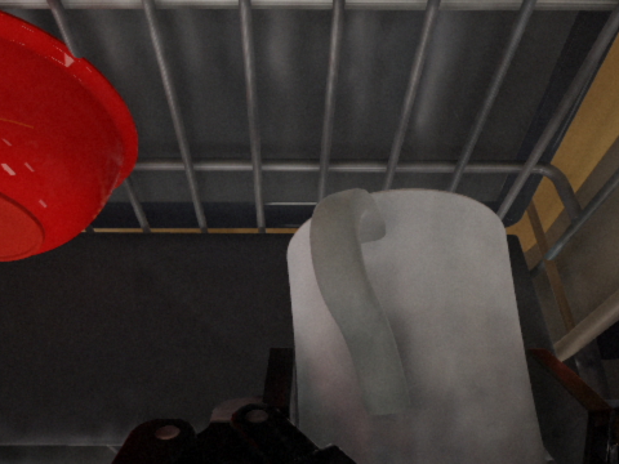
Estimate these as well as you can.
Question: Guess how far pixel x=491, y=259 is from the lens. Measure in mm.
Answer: 150 mm

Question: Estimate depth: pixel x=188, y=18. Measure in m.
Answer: 0.192 m

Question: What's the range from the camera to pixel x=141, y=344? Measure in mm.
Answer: 228 mm

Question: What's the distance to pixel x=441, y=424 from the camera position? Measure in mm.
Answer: 120 mm

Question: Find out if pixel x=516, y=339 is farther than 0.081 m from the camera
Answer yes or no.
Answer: Yes

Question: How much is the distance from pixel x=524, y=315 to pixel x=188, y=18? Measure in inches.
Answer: 7.5 in

